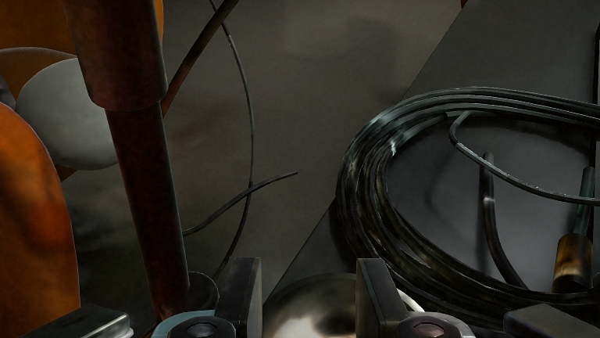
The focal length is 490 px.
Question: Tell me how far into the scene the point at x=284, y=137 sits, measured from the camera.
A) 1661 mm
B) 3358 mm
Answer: A)

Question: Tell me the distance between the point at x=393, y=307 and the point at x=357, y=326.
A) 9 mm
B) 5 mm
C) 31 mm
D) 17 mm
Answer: C)

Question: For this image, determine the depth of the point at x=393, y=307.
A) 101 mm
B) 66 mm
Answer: A)

